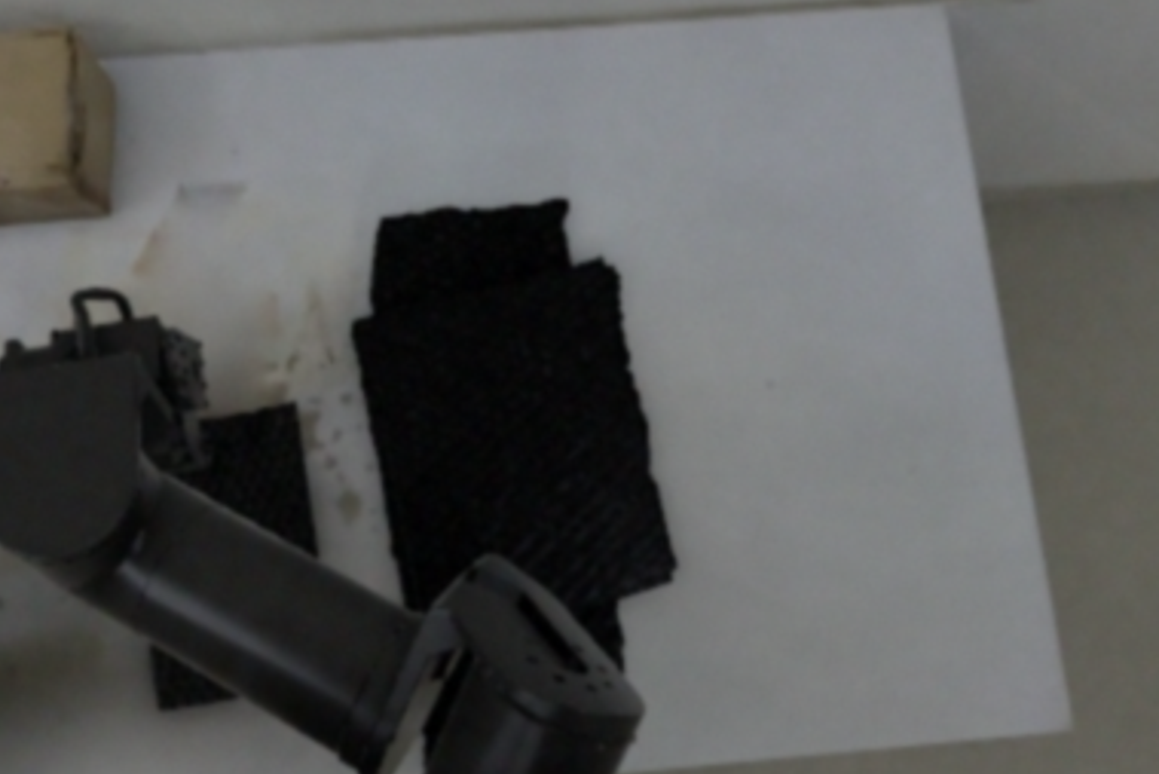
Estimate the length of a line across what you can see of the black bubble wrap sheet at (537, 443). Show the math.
Actual size ≈ 20.6 cm
Opposite edges: (391, 475), (647, 420)
Apparent size = √((647 − 391)² + (475 − 420)²) = 262 px
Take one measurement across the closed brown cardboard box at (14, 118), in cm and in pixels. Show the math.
Actual size ≈ 15.4 cm
Opposite edges: (9, 30), (22, 222)
Apparent size = √((22 − 9)² + (222 − 30)²) = 192 px
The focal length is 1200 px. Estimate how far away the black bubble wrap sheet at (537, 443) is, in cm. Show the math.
Distance from the camera = focal length × actual size ÷ apparent size = 1200 × 20.6 ÷ 262 = 94.4 cm
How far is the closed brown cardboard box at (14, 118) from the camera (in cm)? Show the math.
Distance from the camera = focal length × actual size ÷ apparent size = 1200 × 15.4 ÷ 192 = 96.2 cm
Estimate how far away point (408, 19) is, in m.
1.008
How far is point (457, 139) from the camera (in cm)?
101.7
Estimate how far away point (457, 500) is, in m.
0.934
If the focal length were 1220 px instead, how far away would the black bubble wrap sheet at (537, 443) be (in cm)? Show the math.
Distance from the camera = focal length × actual size ÷ apparent size = 1220 × 20.6 ÷ 262 = 95.9 cm
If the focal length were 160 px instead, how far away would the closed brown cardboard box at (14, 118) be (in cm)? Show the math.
Distance from the camera = focal length × actual size ÷ apparent size = 160 × 15.4 ÷ 192 = 12.8 cm
